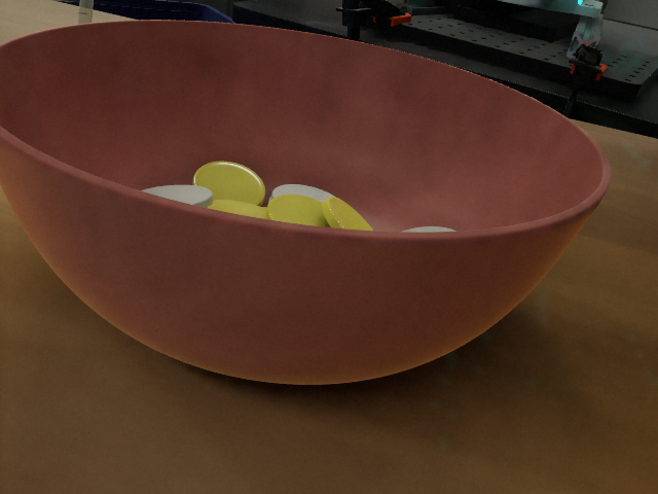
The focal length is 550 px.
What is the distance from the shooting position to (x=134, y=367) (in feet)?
0.480

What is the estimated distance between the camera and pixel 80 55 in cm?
18.5

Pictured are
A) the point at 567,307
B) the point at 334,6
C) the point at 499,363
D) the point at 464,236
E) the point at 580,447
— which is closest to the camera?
the point at 464,236

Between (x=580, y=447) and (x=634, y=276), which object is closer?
(x=580, y=447)

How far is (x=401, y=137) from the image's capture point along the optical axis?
235 mm

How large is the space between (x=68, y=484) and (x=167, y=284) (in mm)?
51

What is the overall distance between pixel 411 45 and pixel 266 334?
541 mm

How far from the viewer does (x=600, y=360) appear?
180mm

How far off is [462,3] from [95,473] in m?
0.682

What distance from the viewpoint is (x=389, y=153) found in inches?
9.34

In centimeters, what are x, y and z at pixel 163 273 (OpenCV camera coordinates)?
(-3.0, 0.5, 10.0)

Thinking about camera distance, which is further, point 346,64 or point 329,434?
point 346,64

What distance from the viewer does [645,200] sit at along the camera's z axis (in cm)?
31.3

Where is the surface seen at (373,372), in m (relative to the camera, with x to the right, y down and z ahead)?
(0.010, 0.028, 0.126)

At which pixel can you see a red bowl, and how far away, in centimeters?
(365, 296), 10.0 centimeters

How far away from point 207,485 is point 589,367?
4.86 inches

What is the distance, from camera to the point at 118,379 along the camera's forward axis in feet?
0.466

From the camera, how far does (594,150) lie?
154 millimetres
